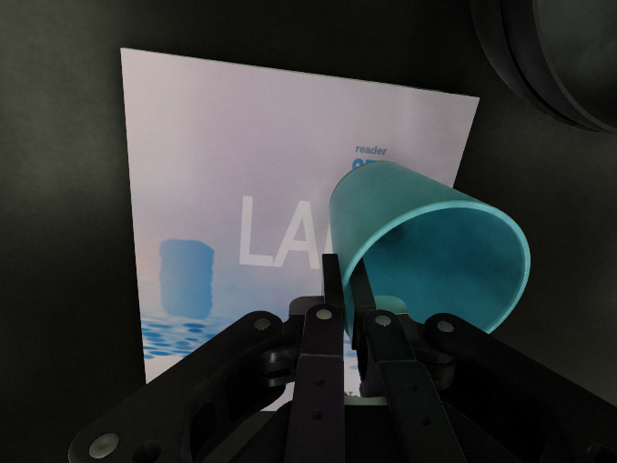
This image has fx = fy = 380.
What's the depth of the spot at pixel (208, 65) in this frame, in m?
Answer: About 0.212 m.
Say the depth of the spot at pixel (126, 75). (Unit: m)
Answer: About 0.213 m.
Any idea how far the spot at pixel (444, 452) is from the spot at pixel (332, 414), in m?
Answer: About 0.023 m.
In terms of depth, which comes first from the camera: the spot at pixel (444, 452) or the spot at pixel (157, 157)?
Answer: The spot at pixel (444, 452).
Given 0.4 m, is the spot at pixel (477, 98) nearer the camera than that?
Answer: Yes.
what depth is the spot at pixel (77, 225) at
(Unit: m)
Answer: About 0.258 m.
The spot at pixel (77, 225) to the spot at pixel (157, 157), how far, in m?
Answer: About 0.081 m.
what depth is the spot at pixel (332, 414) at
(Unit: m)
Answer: About 0.081 m.
